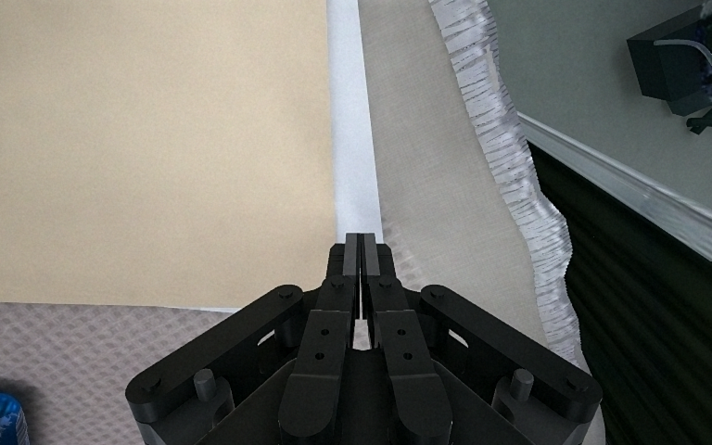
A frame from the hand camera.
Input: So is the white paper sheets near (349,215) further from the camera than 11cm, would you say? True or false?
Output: True.
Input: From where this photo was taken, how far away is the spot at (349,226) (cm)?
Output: 20.2cm.
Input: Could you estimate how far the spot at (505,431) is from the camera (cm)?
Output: 8.8cm.
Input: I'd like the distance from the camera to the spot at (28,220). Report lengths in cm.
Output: 20.1cm.
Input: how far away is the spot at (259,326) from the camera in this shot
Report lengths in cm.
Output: 11.8cm.
